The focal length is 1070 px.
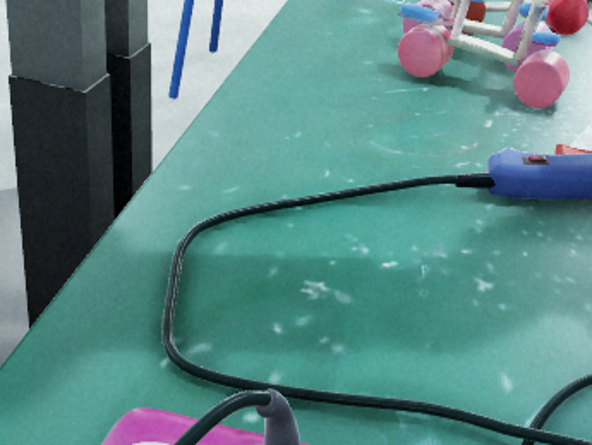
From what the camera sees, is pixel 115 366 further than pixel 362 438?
Yes

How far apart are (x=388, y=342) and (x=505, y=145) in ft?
0.728

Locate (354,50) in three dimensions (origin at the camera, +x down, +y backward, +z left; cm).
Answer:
(-12.0, -75.4, -4.1)

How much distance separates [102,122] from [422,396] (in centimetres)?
70.4

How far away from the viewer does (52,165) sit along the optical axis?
107.9 centimetres

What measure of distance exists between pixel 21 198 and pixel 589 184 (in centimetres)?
69.2

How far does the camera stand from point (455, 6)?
0.748 meters

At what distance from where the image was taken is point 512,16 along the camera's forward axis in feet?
2.399

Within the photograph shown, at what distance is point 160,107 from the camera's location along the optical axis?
2.399 meters

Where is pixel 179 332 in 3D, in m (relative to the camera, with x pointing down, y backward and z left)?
(0.047, -0.461, 0.050)

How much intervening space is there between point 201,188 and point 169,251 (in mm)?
65

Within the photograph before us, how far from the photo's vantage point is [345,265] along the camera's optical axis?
1.689ft

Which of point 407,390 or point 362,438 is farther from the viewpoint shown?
point 407,390

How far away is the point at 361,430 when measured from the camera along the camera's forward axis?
1.357ft

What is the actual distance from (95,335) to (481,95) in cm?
35.0

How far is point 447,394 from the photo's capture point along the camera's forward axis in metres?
0.436

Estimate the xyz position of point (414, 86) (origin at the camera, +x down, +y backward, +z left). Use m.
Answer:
(-0.090, -0.708, -0.079)

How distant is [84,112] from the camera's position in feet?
3.399

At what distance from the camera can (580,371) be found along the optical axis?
454mm

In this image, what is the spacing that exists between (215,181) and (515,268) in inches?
6.59
